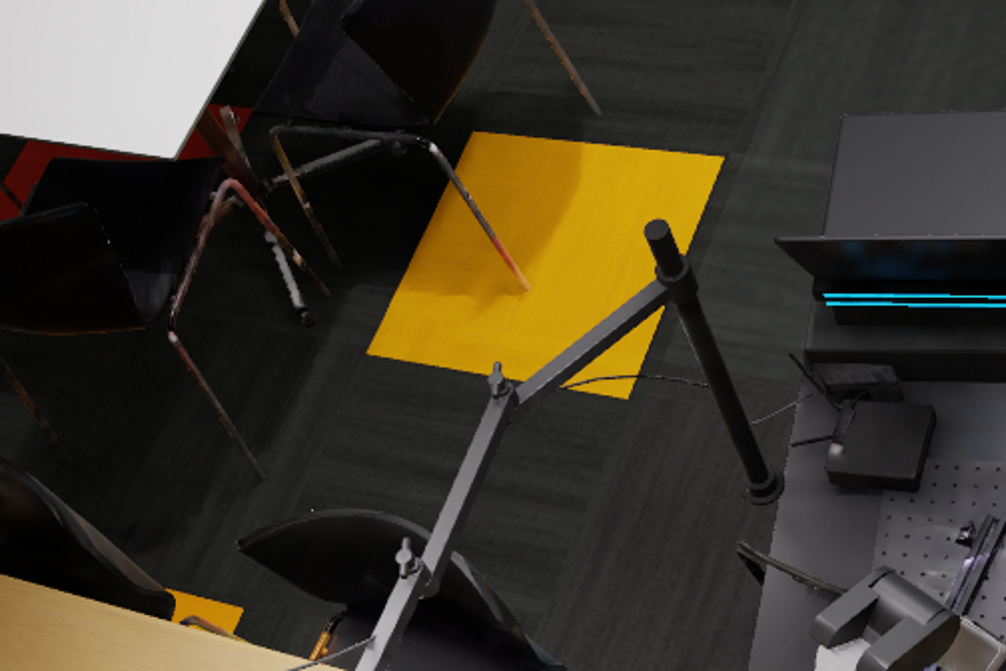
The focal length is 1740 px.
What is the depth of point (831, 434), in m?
2.30
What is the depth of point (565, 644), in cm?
317.2
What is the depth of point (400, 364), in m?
3.64
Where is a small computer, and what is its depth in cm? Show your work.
Pixel: (879, 454)
Endpoints: (832, 439), (928, 449)
Span in pixels = √((928 − 832)² + (449 − 439)²) = 97 px
Actual span ≈ 12.3 cm
Distance from the camera = focal length × actual span / span in pixels = 1740 × 12.3 / 97 = 220.6 cm
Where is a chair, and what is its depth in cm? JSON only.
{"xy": [88, 280], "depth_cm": 314.8}
